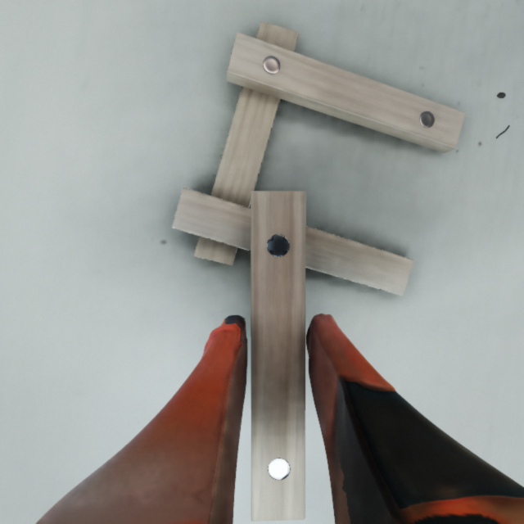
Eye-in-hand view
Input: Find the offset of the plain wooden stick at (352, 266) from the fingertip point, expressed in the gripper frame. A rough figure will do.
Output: It needs 4 cm right, 1 cm up and 4 cm forward.
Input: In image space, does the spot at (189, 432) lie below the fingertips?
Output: Yes.
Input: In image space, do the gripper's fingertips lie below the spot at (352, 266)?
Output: Yes.
